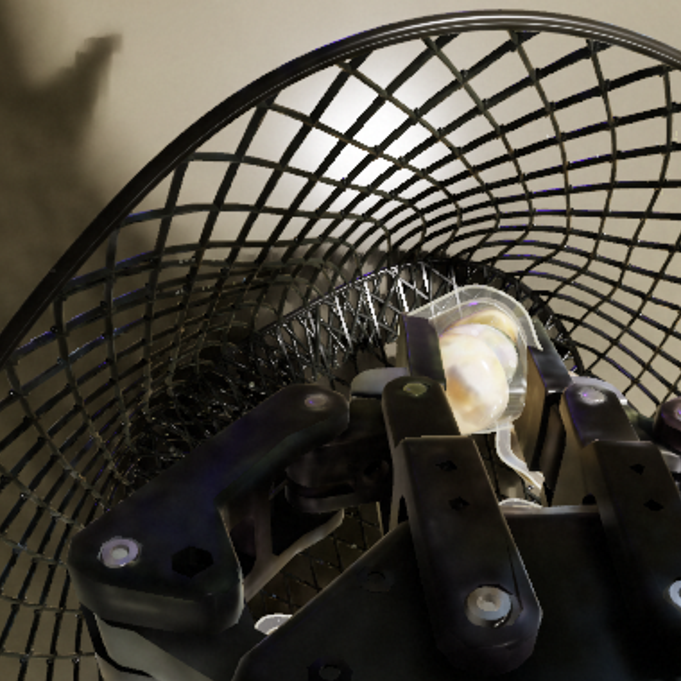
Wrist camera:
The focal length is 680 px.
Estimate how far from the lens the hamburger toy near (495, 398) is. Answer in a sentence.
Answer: It's roughly 5.7 inches from the lens.
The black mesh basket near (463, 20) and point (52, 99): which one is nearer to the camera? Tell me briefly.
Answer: Should be the black mesh basket near (463, 20).
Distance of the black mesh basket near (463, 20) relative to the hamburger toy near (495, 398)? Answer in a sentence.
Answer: They're about 3.3 inches apart.
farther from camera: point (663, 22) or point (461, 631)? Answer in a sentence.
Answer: Point (663, 22) is more distant.
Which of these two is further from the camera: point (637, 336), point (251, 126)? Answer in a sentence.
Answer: The farther one is point (637, 336).
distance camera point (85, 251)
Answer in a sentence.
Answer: It's about 3.3 inches away.
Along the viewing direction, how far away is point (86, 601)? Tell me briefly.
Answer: 3.2 inches.
